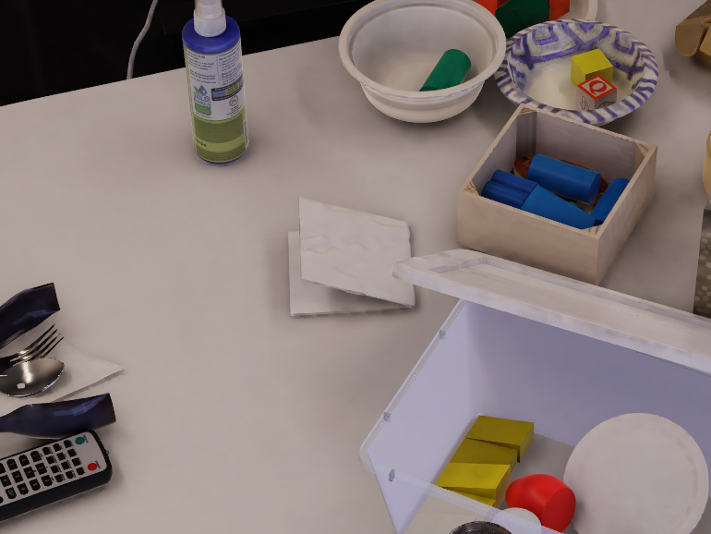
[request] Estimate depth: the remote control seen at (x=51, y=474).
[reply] 5.7 ft
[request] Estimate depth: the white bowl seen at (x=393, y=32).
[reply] 6.9 ft
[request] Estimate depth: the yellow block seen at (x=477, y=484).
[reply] 5.6 ft
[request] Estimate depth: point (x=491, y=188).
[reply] 6.3 ft
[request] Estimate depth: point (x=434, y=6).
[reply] 6.9 ft
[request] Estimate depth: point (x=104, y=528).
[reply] 5.6 ft
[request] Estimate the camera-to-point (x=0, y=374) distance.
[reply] 6.0 ft
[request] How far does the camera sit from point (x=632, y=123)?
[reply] 6.7 ft
